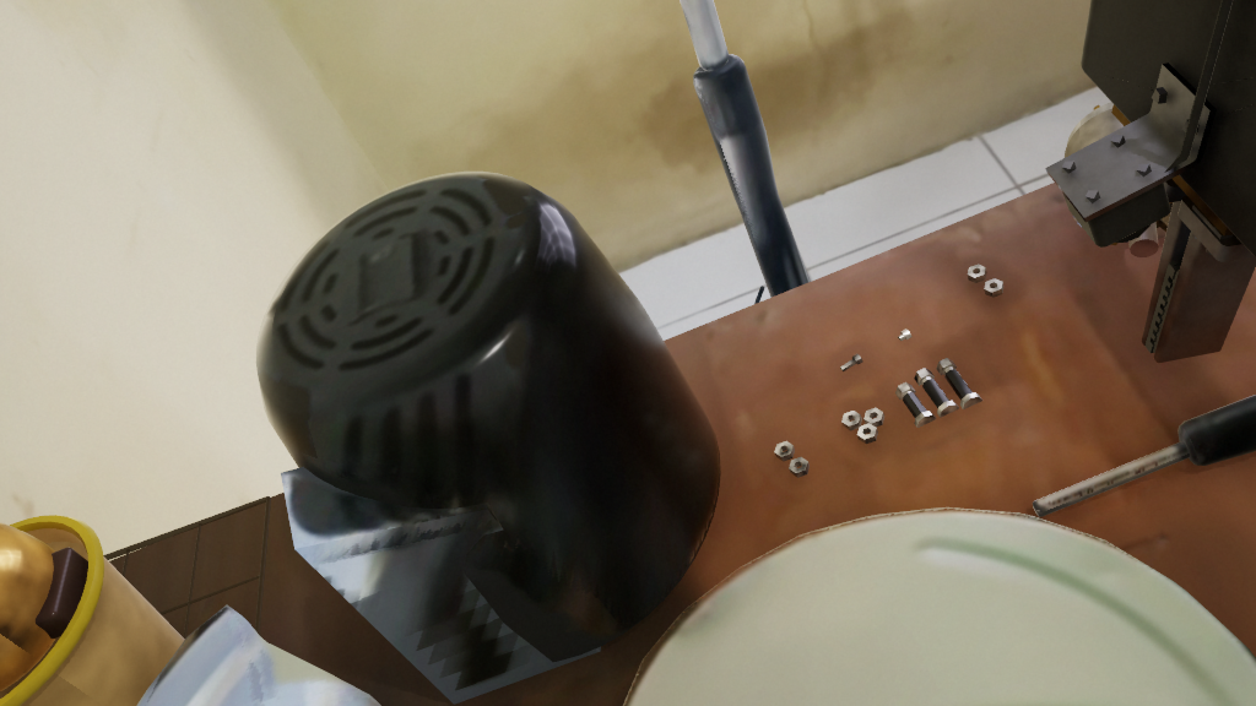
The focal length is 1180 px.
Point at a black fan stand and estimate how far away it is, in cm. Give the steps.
Position in the image: (734, 108)
Endpoints: (717, 151), (766, 135)
Span in the image = sqrt((766 - 717)**2 + (151 - 135)**2) = 52 px
Actual span ~ 4.0 cm
Depth = focal length * actual span / span in the image = 1180 * 4.0 / 52 = 90.8 cm
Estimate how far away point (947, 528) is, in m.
0.390
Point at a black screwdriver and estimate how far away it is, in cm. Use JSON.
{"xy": [1203, 440], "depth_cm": 39.2}
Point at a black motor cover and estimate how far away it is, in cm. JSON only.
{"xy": [497, 419], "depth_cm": 36.2}
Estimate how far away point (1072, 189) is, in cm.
36.0
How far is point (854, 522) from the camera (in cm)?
40.9
